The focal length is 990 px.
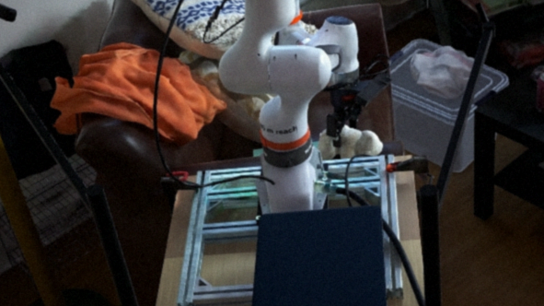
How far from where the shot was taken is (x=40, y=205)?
3530mm

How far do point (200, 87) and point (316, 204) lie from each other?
2.351 ft

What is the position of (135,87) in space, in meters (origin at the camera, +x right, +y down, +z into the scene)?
(-0.379, -0.183, 2.765)

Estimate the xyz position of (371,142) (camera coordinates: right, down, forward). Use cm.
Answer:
(26.3, -2.8, 262.2)

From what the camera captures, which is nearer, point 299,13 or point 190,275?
point 190,275

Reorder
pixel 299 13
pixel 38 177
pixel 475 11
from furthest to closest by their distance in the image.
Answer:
pixel 475 11 > pixel 38 177 > pixel 299 13

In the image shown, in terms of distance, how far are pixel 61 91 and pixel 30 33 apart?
492 millimetres

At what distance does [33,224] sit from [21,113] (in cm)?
40.3

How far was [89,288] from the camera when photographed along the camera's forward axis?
11.131 feet

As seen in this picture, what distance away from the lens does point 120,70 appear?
9.128 ft

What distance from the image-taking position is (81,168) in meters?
3.586

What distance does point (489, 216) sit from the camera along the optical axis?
131.95 inches

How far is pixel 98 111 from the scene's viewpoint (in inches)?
106.18

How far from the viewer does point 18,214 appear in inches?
114.81

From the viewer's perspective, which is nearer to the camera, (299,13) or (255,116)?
(299,13)

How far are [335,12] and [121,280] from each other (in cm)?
164.9

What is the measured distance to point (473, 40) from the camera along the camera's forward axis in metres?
4.123

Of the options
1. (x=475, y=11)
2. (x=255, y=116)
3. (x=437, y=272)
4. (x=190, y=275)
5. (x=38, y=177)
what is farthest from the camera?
(x=475, y=11)

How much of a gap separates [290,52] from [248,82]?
0.116 meters

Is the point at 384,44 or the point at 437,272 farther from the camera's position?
the point at 384,44

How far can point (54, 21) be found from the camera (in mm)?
3270

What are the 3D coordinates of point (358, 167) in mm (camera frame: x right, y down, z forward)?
(215, 36, 2472)

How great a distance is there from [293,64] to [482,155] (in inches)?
47.22
